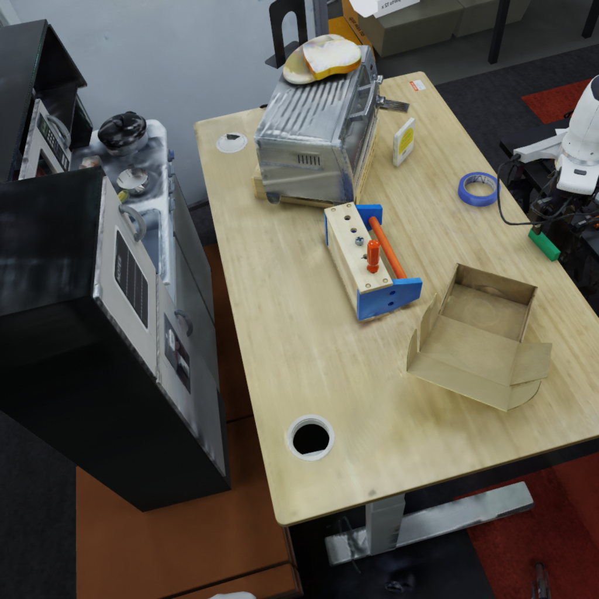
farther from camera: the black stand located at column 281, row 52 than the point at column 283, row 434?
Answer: yep
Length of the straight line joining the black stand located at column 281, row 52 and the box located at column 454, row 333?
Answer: 0.81m
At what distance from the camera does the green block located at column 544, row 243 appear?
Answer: 1.22m
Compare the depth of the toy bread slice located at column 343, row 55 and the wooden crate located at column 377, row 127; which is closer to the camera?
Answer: the toy bread slice
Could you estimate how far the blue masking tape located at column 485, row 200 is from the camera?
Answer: 1.32m
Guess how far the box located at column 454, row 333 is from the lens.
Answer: 1.03m
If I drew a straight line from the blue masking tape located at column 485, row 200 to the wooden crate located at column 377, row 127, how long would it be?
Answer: 0.36m
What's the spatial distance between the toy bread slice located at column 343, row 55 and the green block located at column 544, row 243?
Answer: 0.64m
